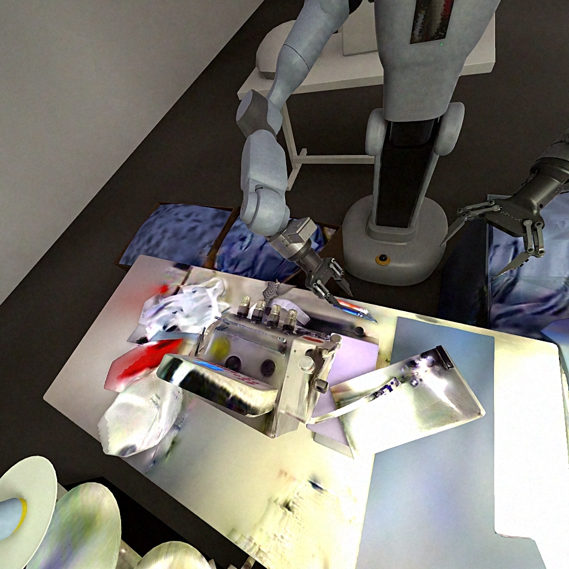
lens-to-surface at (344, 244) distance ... 1.372 meters
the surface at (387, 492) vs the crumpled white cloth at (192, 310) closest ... the surface at (387, 492)
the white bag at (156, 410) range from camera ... 0.579 meters
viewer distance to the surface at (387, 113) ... 0.707 meters
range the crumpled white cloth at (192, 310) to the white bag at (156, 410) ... 0.287 meters
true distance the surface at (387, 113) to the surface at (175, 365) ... 0.855 meters
